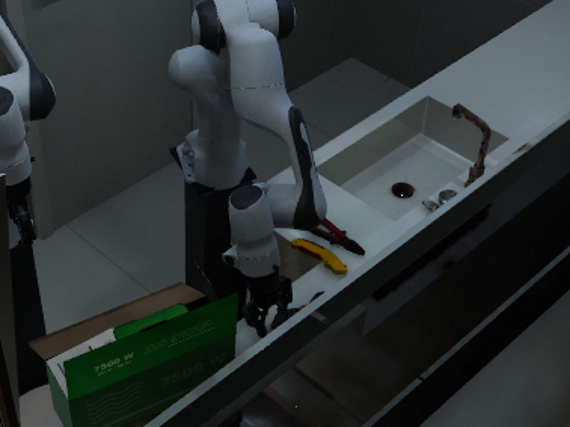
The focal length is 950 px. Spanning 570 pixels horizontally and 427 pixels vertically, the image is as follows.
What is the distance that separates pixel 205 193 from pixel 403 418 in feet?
3.664

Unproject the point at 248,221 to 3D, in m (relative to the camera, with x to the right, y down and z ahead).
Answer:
(-0.075, 0.016, 1.935)

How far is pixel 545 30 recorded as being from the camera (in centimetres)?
321.2

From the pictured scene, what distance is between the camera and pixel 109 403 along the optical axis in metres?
1.851

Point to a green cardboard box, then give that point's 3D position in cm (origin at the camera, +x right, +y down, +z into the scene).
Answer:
(157, 347), at (-24.6, 26.0, 182.4)

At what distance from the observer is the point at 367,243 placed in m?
2.399

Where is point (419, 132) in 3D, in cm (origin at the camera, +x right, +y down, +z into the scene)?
(40.8, -24.6, 298.8)

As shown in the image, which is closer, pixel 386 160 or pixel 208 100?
pixel 208 100

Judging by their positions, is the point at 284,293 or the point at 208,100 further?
the point at 208,100

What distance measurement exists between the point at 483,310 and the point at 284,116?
1.388 meters

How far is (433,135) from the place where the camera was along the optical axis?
9.698 ft

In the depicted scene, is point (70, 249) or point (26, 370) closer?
point (26, 370)

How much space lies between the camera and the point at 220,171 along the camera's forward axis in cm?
249.1

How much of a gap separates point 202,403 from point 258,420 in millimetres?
1203

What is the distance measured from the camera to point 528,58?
308.4cm

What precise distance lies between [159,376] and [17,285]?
2.214ft

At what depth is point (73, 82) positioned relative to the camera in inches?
132.14

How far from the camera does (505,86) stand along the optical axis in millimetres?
2957
